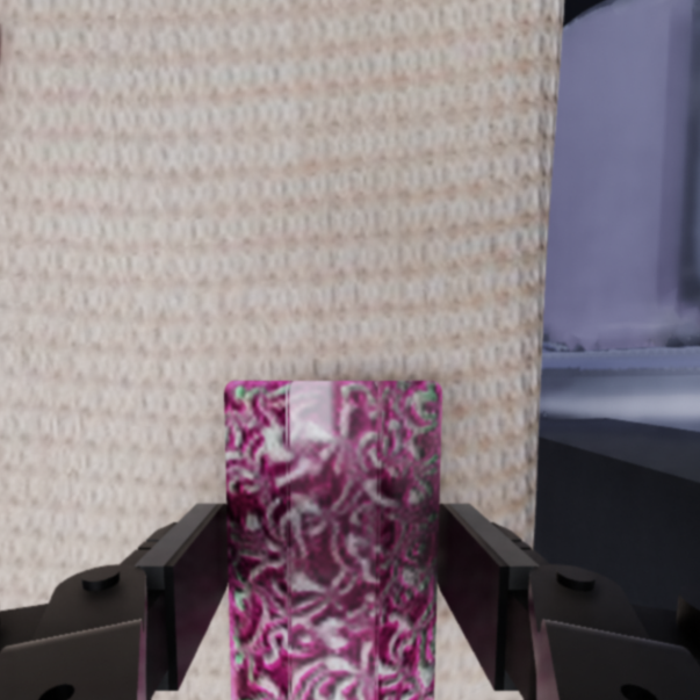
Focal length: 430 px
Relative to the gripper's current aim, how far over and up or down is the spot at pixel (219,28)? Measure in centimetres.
Left: 3.5cm, up: 15.0cm
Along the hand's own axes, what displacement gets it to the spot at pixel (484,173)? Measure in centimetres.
Right: 5.0cm, up: 10.6cm, forward: 4.5cm
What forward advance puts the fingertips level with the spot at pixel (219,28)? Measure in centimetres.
Roughly 4.5cm
